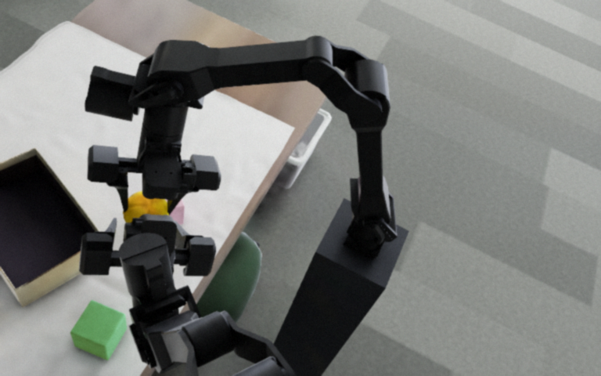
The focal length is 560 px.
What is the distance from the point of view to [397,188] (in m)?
2.222

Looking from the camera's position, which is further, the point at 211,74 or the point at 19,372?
the point at 19,372

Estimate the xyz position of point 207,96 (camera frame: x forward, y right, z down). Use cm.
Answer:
(126.5, -21.1, -20.7)

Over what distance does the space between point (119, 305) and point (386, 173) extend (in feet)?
4.883

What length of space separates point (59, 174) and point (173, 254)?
1.393 feet

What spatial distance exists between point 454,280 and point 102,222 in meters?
1.384

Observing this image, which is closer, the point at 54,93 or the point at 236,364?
the point at 54,93

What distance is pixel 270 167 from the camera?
1.183 meters

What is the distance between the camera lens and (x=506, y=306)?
6.567ft

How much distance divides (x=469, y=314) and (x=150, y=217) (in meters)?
1.491

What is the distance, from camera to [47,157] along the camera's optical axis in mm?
1086

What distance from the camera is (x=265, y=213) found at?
6.645ft

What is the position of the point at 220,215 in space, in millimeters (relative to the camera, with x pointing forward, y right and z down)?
(1087, -157, 54)

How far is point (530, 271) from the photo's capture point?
211.5 cm

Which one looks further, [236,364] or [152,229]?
[236,364]

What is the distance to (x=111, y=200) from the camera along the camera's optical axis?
1059mm

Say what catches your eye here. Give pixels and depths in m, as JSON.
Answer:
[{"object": "green cube", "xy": [91, 334], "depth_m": 0.848}]

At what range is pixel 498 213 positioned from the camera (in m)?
2.253
